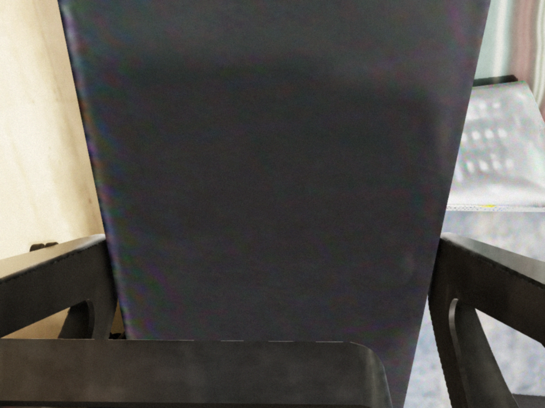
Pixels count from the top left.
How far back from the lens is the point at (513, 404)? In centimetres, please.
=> 11.3 cm
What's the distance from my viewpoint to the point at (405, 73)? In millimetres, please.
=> 109 mm
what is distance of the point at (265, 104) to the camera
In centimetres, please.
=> 11.2 cm
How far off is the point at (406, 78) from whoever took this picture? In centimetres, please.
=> 10.9 cm
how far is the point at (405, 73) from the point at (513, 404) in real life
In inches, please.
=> 2.5 in
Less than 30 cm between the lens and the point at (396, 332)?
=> Yes
